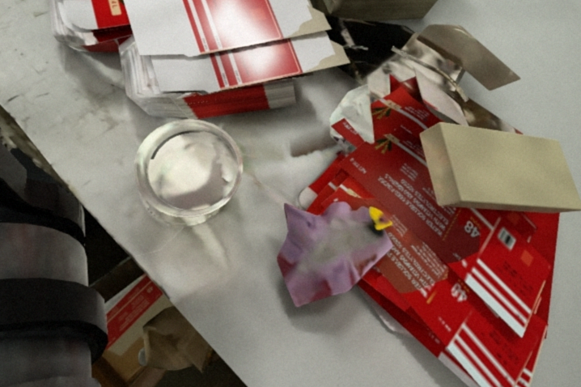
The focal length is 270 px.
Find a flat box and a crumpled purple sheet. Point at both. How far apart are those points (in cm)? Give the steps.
Flat box: pixel (252, 60), depth ~ 28.4 cm
Crumpled purple sheet: pixel (312, 274), depth ~ 27.1 cm
Difference across the image ~ 23.1 cm
Depth difference = 28.4 - 27.1 = 1.3 cm
Distance = sqrt(difference across the image**2 + depth difference**2) = sqrt(23.1**2 + 1.3**2) = 23.1 cm
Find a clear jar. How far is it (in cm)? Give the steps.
Position in the image: (205, 176)
Opposite edges: (188, 119), (188, 217)
Apparent size = 217 - 119 = 98 px
Physical size ~ 9.1 cm
Distance from the camera = focal length * physical size / apparent size = 270 * 9.1 / 98 = 25.1 cm
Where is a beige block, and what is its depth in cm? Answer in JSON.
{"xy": [477, 155], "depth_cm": 28.6}
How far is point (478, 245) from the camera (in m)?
0.312
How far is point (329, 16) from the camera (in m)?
0.399
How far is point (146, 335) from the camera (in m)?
0.392
